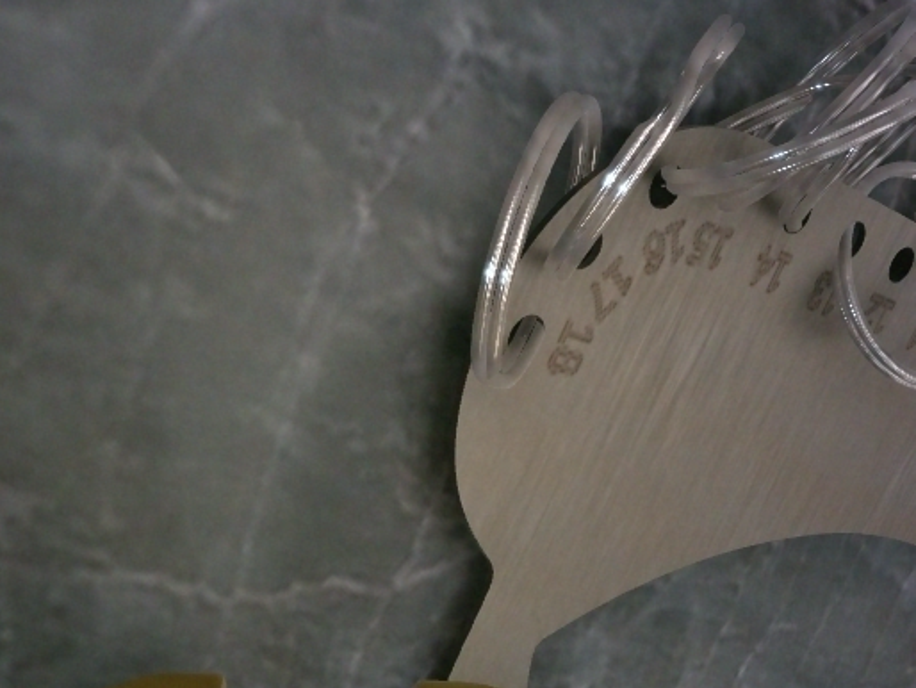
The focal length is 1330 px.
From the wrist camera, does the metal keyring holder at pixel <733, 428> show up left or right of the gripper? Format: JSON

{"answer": "right"}

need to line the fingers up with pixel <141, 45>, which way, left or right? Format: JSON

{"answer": "left"}

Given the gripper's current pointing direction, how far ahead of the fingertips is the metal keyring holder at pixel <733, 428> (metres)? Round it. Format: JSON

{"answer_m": 0.04}

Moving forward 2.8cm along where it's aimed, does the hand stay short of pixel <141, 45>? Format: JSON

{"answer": false}

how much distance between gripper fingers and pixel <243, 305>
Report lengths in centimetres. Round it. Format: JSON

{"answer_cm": 3}

